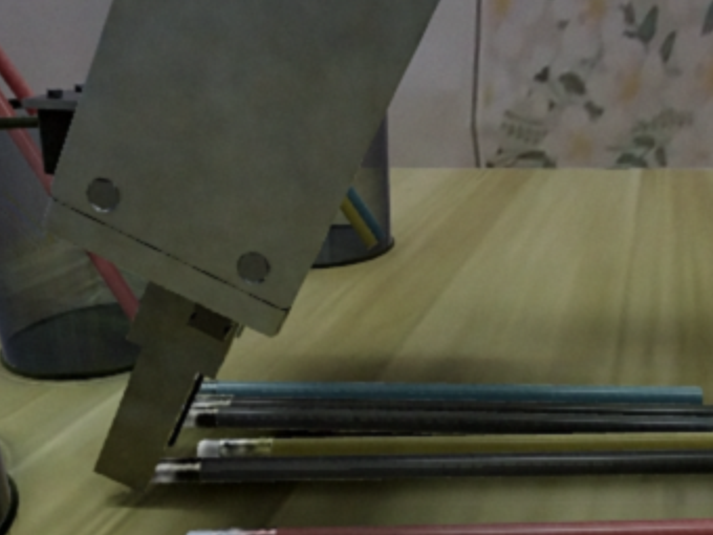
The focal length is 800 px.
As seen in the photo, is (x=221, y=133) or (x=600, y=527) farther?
(x=600, y=527)

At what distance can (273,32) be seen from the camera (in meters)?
0.123

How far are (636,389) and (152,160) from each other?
0.607 feet

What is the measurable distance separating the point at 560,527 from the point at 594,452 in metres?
0.038

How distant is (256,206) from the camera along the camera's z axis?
0.429 feet

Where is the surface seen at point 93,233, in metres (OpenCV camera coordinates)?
(-0.044, -0.005, 0.134)

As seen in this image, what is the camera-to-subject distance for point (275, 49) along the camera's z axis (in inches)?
4.86

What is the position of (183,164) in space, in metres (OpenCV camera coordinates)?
(-0.027, -0.016, 0.130)

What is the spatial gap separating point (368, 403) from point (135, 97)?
154mm

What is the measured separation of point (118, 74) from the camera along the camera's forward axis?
0.415 ft

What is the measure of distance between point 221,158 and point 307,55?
0.021 metres

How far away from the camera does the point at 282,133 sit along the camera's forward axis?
127 mm

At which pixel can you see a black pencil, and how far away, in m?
[548,460], 0.219 m

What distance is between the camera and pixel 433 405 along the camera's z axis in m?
0.254

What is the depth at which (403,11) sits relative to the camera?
0.395ft

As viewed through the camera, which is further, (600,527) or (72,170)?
(600,527)

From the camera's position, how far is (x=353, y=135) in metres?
0.126

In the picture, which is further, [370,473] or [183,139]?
[370,473]
